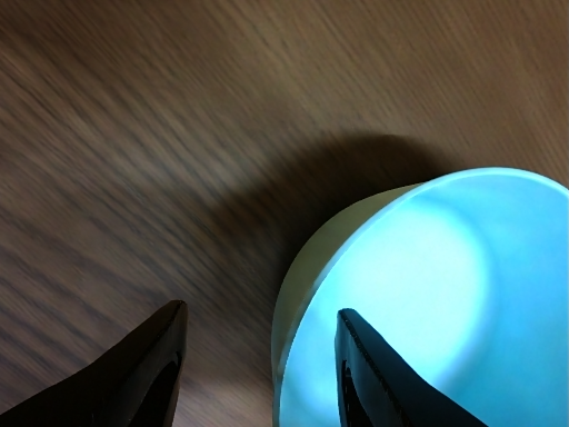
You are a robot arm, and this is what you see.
Prompt: Give me the range from the camera to the surface at 463,326.
Response: About 15.4 centimeters.

Prompt: What's the depth to the surface at 520,81?
Response: The camera is 14.8 centimeters from the surface at 520,81.

Prompt: the depth at the surface at 297,202?
Response: It's 12.9 centimeters away.

Prompt: checking depth order, the surface at 229,155 or the surface at 472,299 nearer the camera?
Response: That's the surface at 229,155.

Prompt: I want to know how far the surface at 113,177 is from the camera.
Response: Depth: 11.1 centimeters.

Prompt: What is the distance between the camera and the surface at 249,336?
Response: Somewhere near 13.2 centimeters.

Prompt: Could you tell me how far apart the surface at 229,155 and the surface at 297,202 really are?
Response: Approximately 3.0 centimeters.

